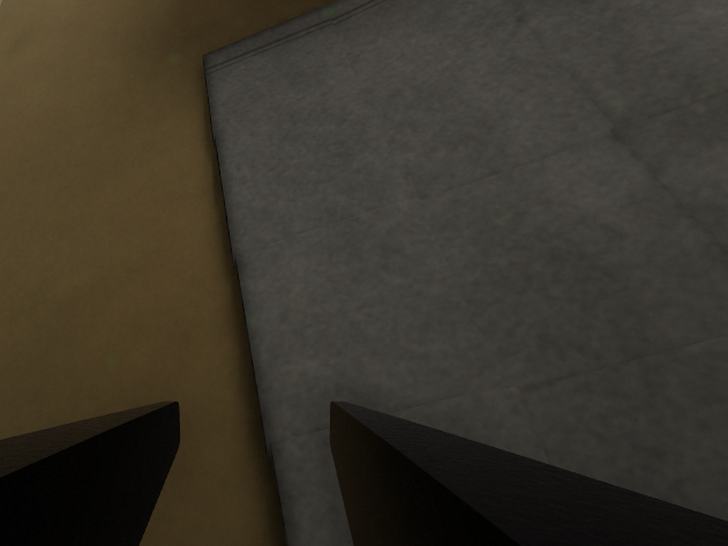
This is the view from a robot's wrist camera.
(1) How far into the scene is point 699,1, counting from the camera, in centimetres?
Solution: 16.4 cm
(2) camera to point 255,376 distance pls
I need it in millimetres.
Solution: 117 mm
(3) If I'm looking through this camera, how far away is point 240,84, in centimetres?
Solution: 18.2 cm
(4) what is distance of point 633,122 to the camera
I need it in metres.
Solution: 0.145 m
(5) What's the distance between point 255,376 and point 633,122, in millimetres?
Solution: 146 mm
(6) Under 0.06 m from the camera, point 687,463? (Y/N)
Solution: N
